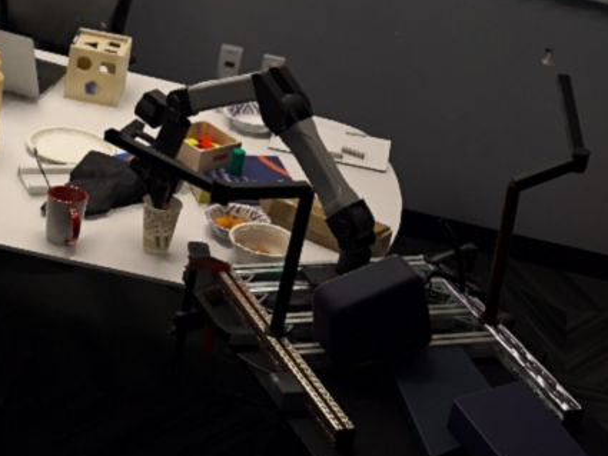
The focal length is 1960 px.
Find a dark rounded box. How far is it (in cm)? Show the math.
Location: (344, 328)
Opposite edges: (313, 325), (427, 297)
Size in pixels = √((427 - 313)² + (325 - 297)²) = 117 px
Real size ≈ 22.0 cm
Distance = focal length × real size / size in pixels = 1960 × 22.0 / 117 = 368.5 cm
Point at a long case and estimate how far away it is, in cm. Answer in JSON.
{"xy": [508, 415], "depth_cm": 345.4}
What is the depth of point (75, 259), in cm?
414.1
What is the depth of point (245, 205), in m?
4.517
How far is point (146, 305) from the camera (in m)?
5.618
